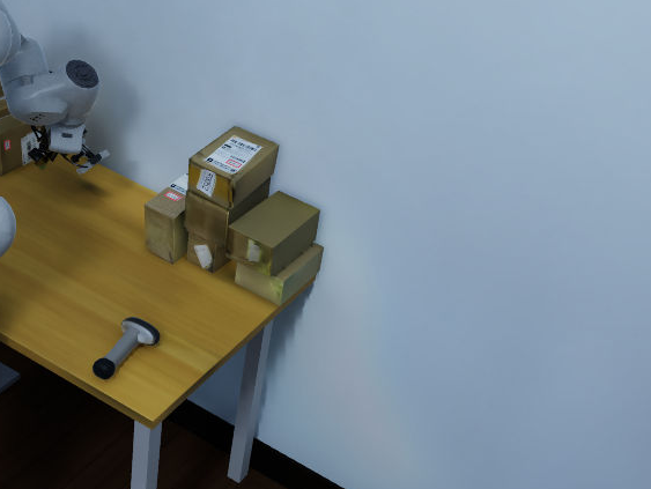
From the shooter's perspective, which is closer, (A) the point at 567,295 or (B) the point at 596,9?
(B) the point at 596,9

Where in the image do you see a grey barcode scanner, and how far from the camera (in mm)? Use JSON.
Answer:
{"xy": [141, 334], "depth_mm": 1928}

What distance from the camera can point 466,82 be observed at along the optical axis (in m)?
1.826

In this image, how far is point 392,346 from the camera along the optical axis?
2.236 meters

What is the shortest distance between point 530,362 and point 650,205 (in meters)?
0.475

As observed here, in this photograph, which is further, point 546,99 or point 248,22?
point 248,22

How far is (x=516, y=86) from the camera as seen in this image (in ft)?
5.827

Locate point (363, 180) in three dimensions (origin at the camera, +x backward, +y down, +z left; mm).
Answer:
(-2059, -136, -82)

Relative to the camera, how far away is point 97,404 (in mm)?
2810

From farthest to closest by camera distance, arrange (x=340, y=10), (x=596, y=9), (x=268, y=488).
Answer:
(x=268, y=488), (x=340, y=10), (x=596, y=9)

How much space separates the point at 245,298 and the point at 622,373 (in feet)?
2.692

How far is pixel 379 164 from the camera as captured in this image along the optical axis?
6.619 ft

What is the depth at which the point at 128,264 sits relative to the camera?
2.162 metres

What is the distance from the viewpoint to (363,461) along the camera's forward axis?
2.474m

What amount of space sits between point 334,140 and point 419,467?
2.859 ft

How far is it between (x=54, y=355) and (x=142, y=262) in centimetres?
34.3

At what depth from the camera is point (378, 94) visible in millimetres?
1939

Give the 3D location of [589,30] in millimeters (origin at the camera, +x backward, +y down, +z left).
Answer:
(-1658, -372, -459)
